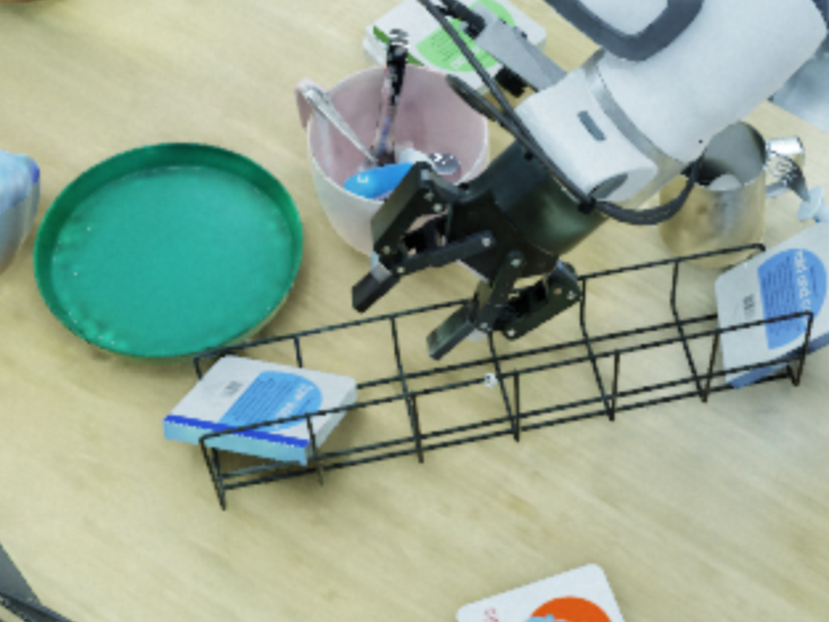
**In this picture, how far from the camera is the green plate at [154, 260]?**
1.35 m.

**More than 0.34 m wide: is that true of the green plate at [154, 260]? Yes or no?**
No.

